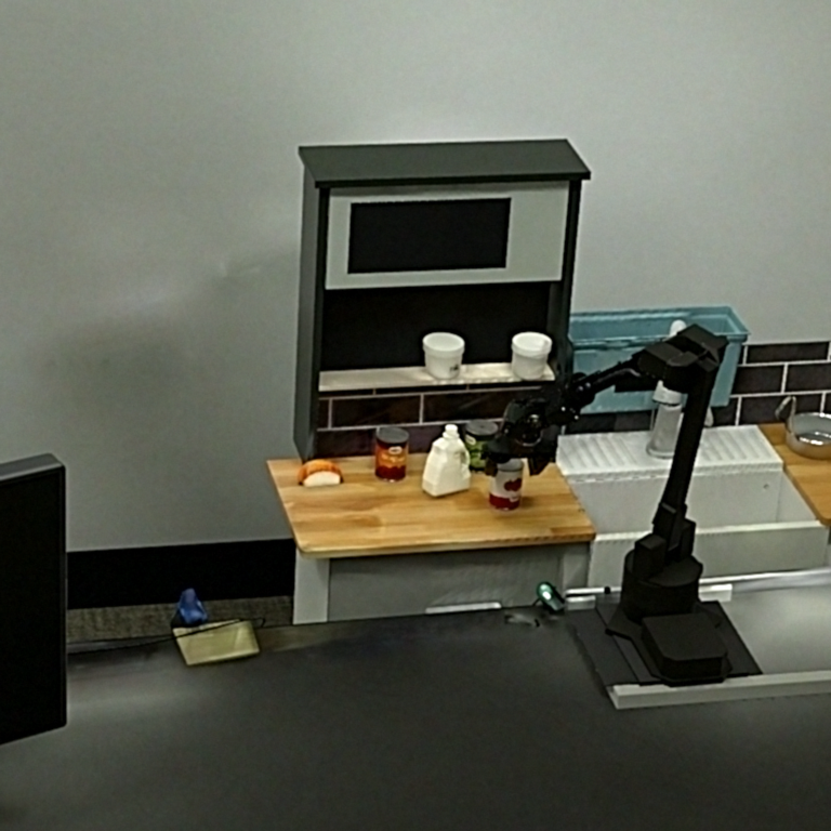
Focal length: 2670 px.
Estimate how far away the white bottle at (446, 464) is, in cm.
367.8
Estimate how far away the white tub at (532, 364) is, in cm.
377.3
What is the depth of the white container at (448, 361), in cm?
377.3
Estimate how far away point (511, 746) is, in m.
3.098
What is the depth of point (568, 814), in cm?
298.3
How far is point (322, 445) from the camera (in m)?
3.627
